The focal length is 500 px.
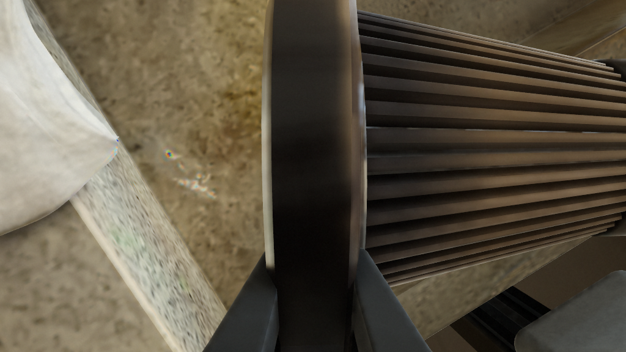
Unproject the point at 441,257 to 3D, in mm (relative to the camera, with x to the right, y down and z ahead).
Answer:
(28, 18, 110)

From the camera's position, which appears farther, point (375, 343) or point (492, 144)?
point (492, 144)

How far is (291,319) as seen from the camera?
0.276 feet

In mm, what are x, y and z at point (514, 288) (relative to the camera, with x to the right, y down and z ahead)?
(334, 187, 827)

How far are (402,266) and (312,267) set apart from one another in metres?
0.037

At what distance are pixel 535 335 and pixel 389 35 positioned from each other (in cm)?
54.3

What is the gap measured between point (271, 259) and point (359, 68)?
3.3 centimetres

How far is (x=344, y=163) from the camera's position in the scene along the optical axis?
0.235 ft

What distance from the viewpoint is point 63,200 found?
19.5cm

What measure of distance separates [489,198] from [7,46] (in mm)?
187

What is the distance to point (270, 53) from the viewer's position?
7.3cm

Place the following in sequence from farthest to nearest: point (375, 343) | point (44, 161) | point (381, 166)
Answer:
point (44, 161), point (381, 166), point (375, 343)

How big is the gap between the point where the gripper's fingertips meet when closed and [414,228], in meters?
0.022

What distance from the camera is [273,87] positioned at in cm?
7.1

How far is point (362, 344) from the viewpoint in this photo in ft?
0.240

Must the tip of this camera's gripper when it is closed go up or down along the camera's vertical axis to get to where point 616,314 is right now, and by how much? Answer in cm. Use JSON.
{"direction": "down", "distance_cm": 12.7}

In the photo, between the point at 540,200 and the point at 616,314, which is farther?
the point at 616,314

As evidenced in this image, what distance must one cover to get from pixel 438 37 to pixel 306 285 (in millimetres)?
66

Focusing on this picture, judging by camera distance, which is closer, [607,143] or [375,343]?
[375,343]

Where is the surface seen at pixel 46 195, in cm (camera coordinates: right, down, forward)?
(-10.2, 0.8, 19.1)

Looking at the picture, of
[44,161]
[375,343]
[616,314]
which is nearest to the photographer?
[375,343]

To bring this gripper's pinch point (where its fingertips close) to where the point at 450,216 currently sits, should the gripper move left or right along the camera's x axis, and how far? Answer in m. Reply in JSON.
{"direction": "right", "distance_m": 0.028}

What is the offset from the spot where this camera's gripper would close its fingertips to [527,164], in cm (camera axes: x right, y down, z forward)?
(4.4, -2.1, 0.3)

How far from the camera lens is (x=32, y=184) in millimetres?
188

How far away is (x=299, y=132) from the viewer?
71 mm

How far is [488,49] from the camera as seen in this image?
111mm
